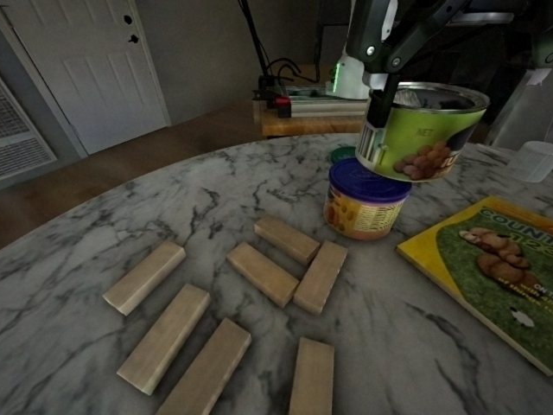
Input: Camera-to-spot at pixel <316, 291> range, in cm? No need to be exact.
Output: ~20 cm
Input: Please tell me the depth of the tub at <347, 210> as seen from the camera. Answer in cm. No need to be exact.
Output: ~24 cm
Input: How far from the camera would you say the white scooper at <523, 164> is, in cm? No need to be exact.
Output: ~36 cm
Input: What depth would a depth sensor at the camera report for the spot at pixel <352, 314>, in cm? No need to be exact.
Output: ~20 cm
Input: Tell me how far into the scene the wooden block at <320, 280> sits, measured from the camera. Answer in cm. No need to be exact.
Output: ~20 cm
